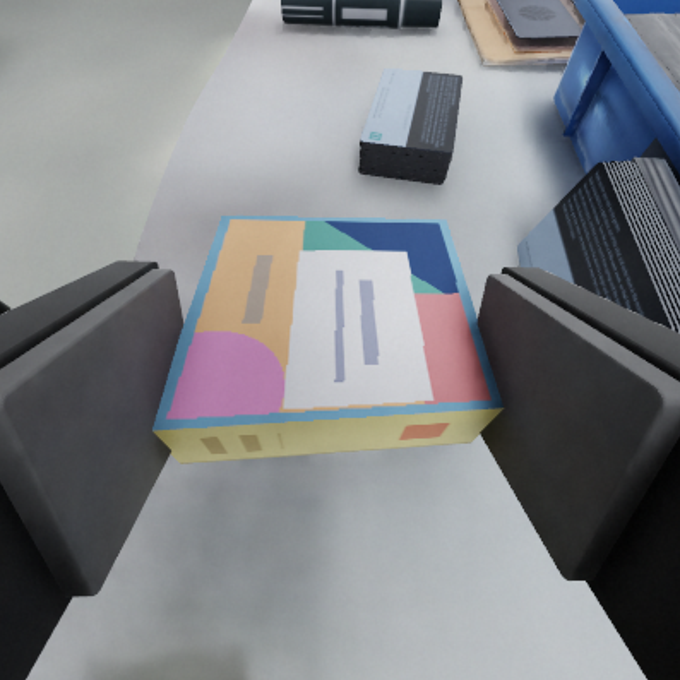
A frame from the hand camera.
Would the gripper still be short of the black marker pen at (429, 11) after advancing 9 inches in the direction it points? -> Yes.
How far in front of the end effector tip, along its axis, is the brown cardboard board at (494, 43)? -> 12.3 inches.
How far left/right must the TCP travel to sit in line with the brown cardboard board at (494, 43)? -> Right: 5.7 inches.
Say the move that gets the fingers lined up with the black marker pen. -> Right: 3.7 inches, up: 5.7 inches.
